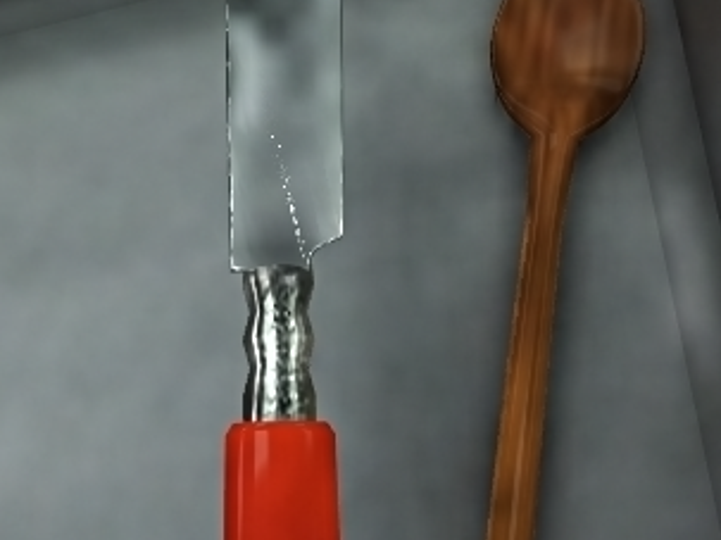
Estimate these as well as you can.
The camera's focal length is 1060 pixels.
Input: How much larger is the depth of the point at 508,369 than that of the point at 262,465 in cm?
Output: 17.8
Input: Let me know the depth of the brown wooden spoon at 560,96. (in cm)
Output: 31.3
Input: What's the distance from my viewpoint to the knife at 277,129 in cm?
Output: 14.3
Input: Camera distance of the point at 615,141 in cm?
Output: 31.8
Input: Please report the distance between the lens and the point at 108,134. (in cm)
Output: 33.3
Input: I'm checking: the point at 460,27 further than 20 cm from the camera?
Output: yes
Input: How far into the scene is the point at 122,91, counting from the camera in cm?
Output: 33.4
